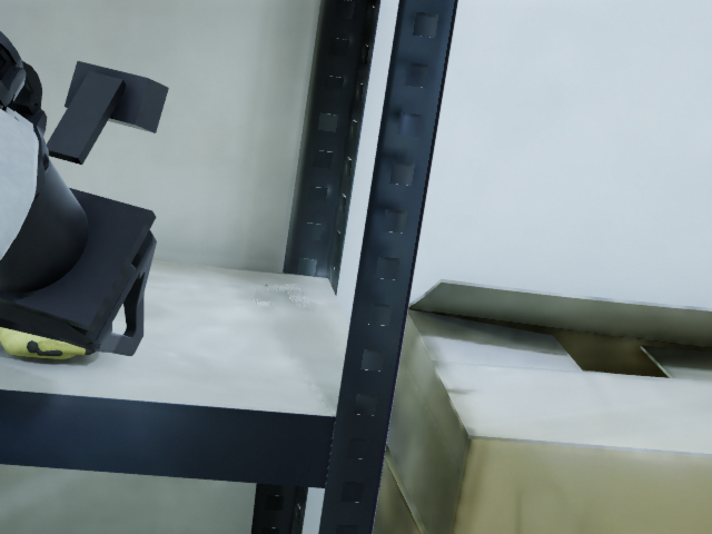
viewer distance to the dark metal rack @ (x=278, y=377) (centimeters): 103.9
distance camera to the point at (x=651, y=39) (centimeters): 126.1
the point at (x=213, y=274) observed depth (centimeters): 123.8
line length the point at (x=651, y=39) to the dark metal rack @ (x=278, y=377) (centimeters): 44.6
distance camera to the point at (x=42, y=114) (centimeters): 70.2
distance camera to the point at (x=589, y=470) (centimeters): 108.1
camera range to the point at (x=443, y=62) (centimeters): 92.8
